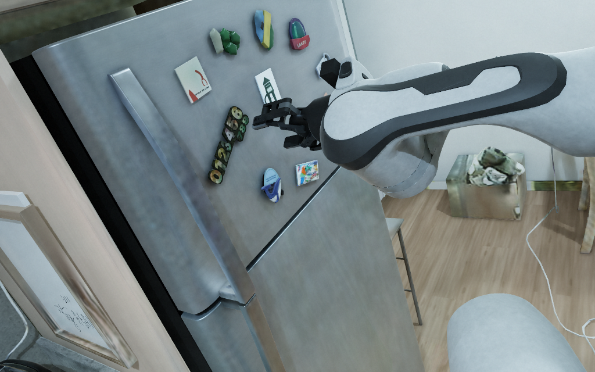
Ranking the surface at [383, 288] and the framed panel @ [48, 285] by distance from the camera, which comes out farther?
surface at [383, 288]

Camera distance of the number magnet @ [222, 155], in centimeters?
78.8

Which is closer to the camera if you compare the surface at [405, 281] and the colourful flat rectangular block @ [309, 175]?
colourful flat rectangular block @ [309, 175]

